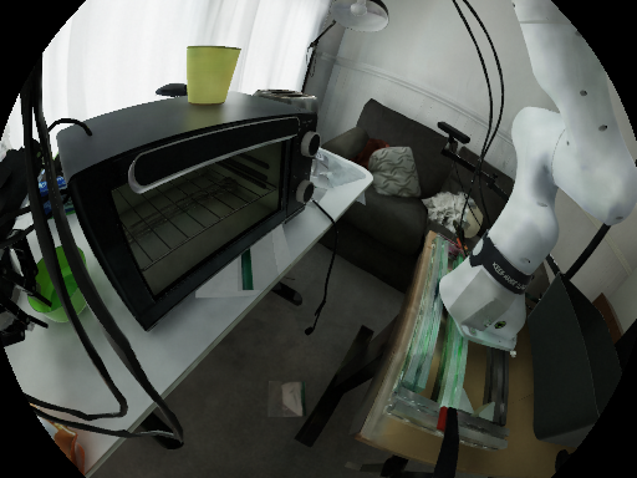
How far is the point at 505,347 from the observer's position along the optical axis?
295 millimetres

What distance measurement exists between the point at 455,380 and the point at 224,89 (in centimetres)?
55.2

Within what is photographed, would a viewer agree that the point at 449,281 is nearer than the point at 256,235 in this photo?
No

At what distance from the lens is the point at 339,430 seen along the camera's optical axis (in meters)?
0.723

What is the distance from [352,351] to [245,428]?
575mm

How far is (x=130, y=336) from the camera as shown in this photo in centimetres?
19.7

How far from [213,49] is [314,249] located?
4.431 ft

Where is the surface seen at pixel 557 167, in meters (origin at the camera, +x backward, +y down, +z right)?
(-0.176, -0.097, 0.324)

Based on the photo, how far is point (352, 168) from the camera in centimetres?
68.9

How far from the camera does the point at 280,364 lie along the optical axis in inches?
35.41

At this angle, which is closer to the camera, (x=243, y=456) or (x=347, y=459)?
(x=243, y=456)

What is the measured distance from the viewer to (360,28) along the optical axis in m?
0.563

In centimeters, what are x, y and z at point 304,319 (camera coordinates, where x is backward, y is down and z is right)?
(-110.5, 40.4, -7.2)

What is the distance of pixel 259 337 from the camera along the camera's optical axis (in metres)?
0.966

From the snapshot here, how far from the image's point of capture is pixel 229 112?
23.6 centimetres

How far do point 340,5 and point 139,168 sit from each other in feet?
2.895
